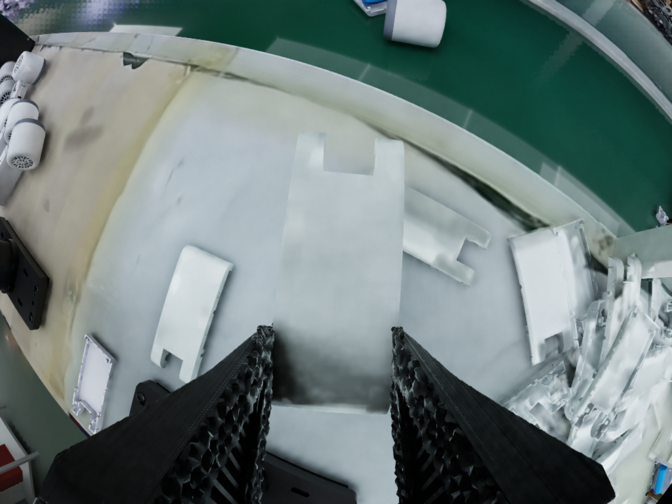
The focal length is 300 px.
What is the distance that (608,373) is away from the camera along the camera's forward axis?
15.0 cm

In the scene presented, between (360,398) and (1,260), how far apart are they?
410 millimetres

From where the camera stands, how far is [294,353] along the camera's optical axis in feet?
0.296

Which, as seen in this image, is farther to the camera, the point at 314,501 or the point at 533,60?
the point at 533,60

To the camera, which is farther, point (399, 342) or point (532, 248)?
point (532, 248)

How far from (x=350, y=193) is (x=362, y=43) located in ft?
0.795

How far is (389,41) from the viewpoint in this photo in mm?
247

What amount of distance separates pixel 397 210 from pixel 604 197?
290 millimetres

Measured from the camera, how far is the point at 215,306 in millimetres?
201

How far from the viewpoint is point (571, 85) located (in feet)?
0.763

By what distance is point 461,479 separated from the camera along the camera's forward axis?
35mm

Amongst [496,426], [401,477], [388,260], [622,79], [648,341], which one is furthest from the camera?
[622,79]

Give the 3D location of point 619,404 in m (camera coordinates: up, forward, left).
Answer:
(-0.124, 0.138, -0.231)

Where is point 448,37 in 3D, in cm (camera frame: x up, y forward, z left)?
(23.1, 24.5, -12.2)

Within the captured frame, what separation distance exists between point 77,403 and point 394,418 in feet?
1.073

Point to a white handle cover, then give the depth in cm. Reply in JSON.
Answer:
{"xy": [90, 383], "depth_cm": 20.5}

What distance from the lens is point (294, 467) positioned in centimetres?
18.2

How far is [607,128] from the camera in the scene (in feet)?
0.737
